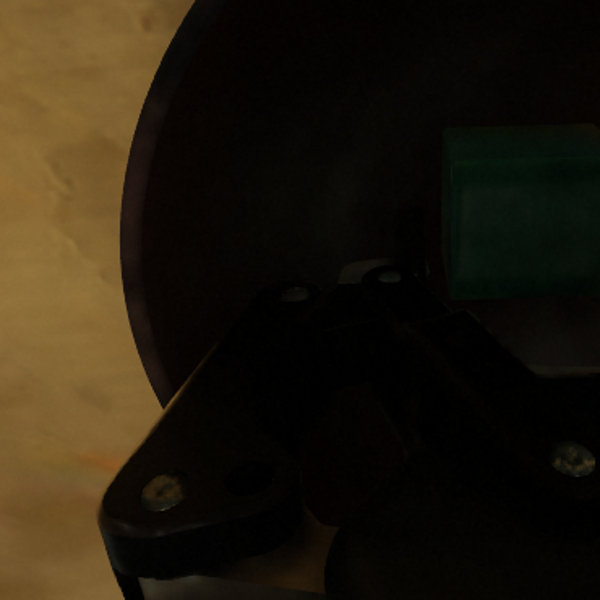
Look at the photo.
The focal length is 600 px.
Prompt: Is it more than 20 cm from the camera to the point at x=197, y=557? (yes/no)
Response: No.

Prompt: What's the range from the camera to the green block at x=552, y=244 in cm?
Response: Around 13.5 cm.

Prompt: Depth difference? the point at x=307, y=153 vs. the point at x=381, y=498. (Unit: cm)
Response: Around 7.3 cm.

